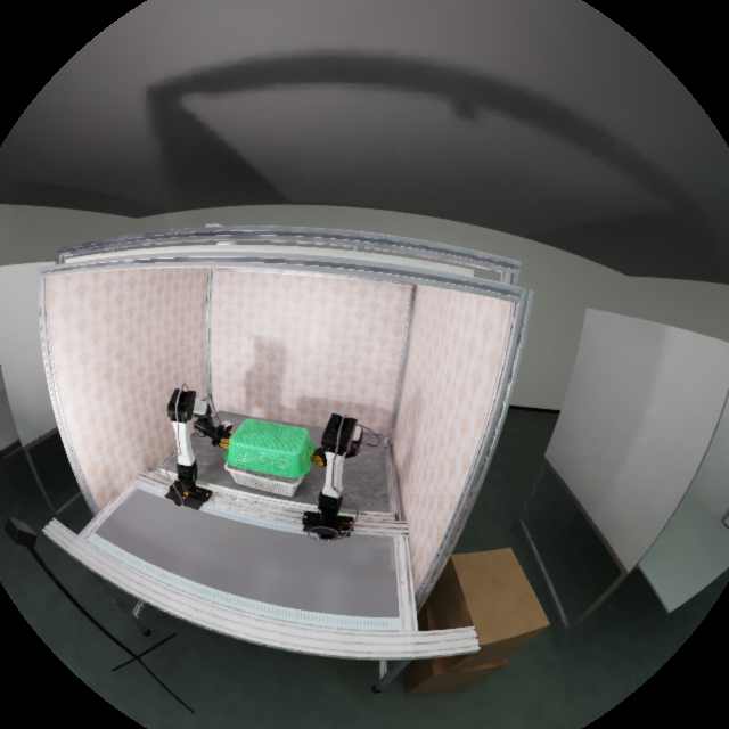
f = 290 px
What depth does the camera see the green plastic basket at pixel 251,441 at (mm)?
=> 1110
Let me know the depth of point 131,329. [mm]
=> 951
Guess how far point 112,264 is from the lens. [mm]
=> 465
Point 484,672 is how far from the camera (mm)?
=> 626
